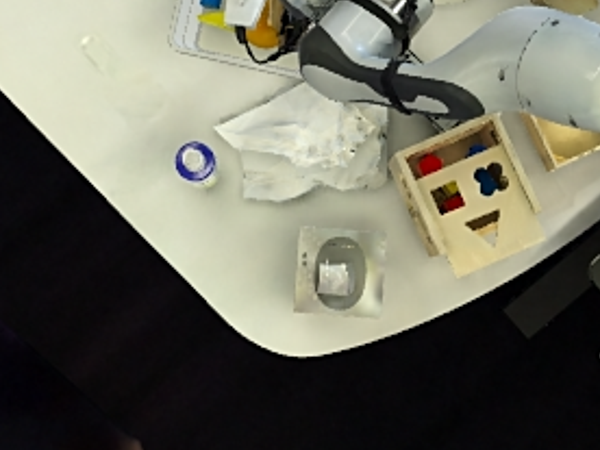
- Which is closer: pixel (20,266), the wooden shape sorter box near (488,218)?
= wooden shape sorter box near (488,218)
- Does the crumpled white sheet near (329,144) fall at a range of less than 3 m from the camera? Answer yes or no.
= Yes
- What is the distance between the camera and pixel (270,253)? [m] Digits only.
= 1.85
- Depth reading at pixel (203,201)? [m] Digits only.
= 1.85
- Tell me which of pixel (314,198) and pixel (416,346) sits nearer to the lens.
= pixel (314,198)
- Give me the direct distance from pixel (270,253) to the wooden shape sorter box near (488,218). [m] Digits only.
= 0.30
